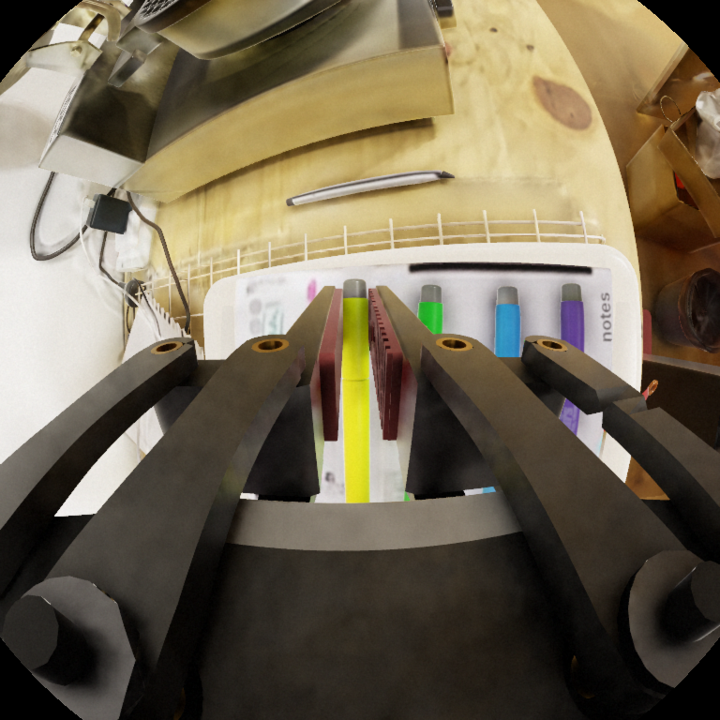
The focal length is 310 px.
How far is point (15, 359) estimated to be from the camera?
204mm

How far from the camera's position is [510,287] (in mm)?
121

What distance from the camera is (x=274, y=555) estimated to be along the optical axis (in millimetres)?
20

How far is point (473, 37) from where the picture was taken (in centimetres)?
17.7

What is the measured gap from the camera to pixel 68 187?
0.796 ft

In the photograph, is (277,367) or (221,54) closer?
(277,367)

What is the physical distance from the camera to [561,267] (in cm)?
11.9

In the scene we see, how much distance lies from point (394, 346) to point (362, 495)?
0.303 feet

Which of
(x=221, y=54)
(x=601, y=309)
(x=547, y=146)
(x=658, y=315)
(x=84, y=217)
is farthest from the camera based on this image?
(x=658, y=315)

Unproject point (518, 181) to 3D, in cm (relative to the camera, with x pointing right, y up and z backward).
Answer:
(12.2, 13.8, -19.3)

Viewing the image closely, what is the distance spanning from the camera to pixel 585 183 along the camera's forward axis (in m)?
0.17

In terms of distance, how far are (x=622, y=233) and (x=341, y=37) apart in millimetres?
251

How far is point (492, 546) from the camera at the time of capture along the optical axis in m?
0.02

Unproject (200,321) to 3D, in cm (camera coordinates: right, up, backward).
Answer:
(-17.2, 4.2, -30.6)

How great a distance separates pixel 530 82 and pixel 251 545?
0.34 meters

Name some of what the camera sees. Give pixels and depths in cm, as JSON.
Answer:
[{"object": "yellow marker", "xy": [351, 389], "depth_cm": 12.5}, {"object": "silver pen", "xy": [427, 176], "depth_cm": 20.8}, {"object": "black usb charger", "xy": [103, 214], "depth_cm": 25.2}, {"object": "wire rack", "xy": [211, 278], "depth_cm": 26.9}]

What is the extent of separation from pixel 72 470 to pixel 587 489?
0.159 feet

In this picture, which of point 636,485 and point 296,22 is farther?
point 636,485
